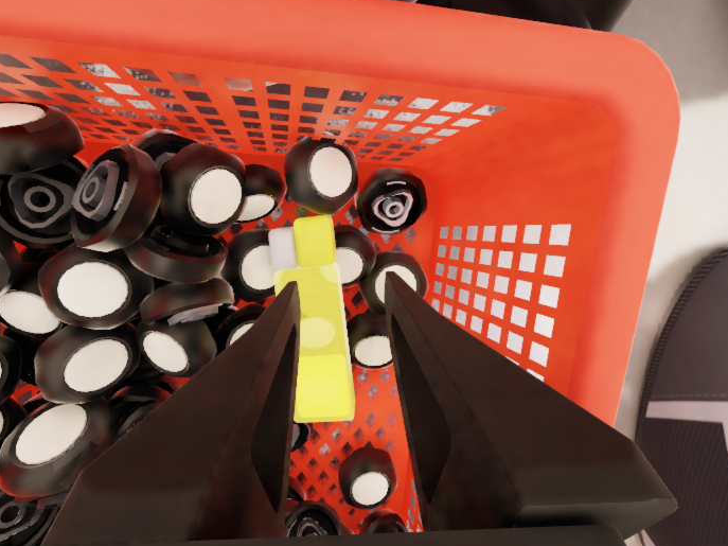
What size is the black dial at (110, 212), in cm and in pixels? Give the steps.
Physical size ≈ 3.0 cm
Endpoints: (96, 250), (136, 148)
Size in pixels = √((136 − 96)² + (250 − 148)²) = 110 px
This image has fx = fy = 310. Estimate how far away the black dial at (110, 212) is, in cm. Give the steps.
Distance from the camera = focal length × physical size / size in pixels = 310 × 3.0 / 110 = 8.5 cm
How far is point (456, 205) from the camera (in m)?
0.135
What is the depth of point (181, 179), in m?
0.091
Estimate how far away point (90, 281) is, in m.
0.097
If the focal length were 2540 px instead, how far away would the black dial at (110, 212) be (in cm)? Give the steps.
Distance from the camera = focal length × physical size / size in pixels = 2540 × 3.0 / 110 = 69.3 cm
